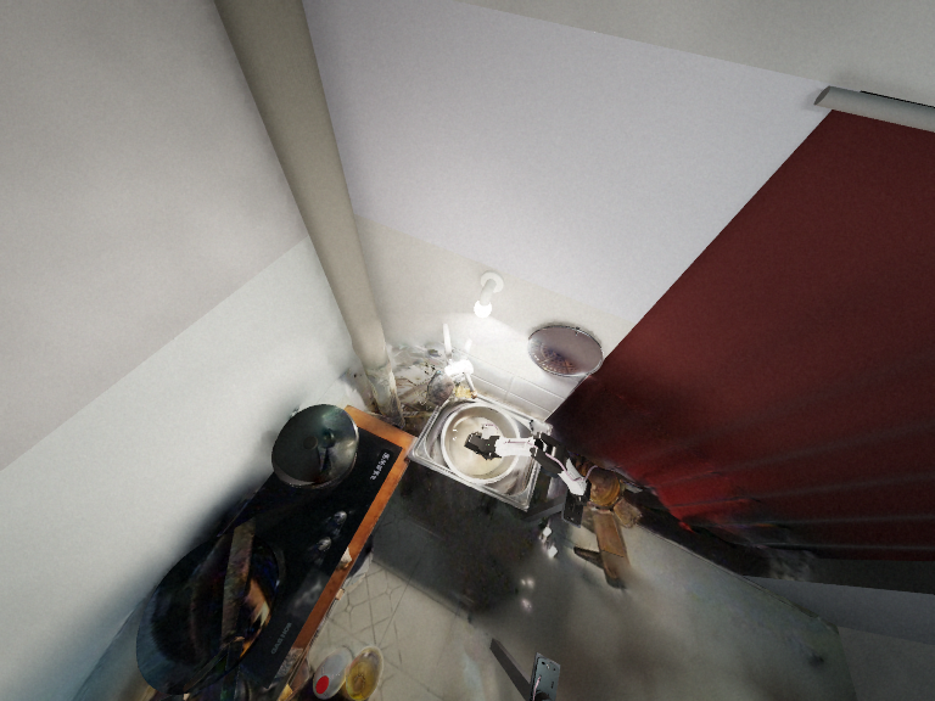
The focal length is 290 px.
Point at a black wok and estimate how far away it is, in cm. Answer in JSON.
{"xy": [178, 659], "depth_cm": 76.3}
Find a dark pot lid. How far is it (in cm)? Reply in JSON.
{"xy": [301, 452], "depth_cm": 92.4}
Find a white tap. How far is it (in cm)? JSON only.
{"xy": [451, 366], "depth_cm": 107.0}
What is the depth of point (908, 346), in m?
0.57
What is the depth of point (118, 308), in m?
0.53
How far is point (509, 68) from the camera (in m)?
0.51
